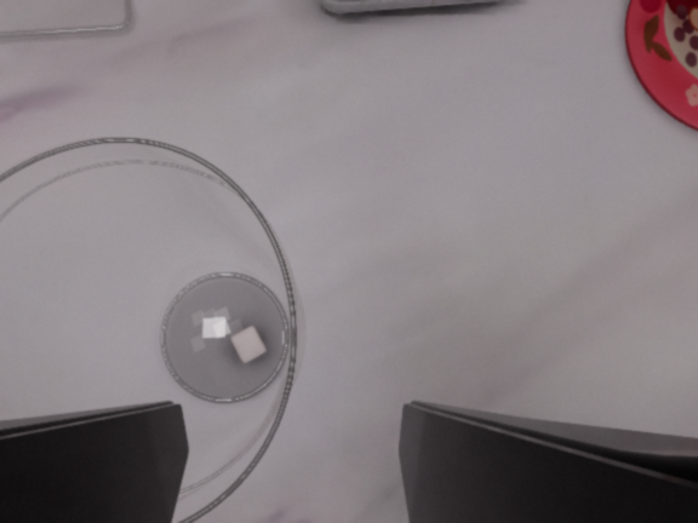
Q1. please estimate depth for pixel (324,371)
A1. 0.268 m.

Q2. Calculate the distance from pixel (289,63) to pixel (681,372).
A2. 0.251 m.

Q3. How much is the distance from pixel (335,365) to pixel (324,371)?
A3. 0.006 m.

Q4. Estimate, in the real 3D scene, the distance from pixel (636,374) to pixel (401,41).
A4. 0.207 m.

